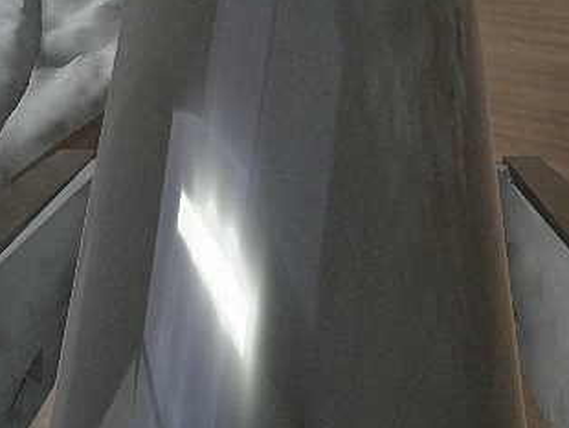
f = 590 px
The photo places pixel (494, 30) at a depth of 8.6 inches.
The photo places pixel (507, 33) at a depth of 8.5 inches.
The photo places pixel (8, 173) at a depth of 7.8 inches.
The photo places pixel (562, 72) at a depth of 7.8 inches.
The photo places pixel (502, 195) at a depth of 2.5 inches.
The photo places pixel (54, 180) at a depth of 2.5 inches.
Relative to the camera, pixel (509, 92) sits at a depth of 7.9 inches.
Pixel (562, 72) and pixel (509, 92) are 0.8 inches apart.
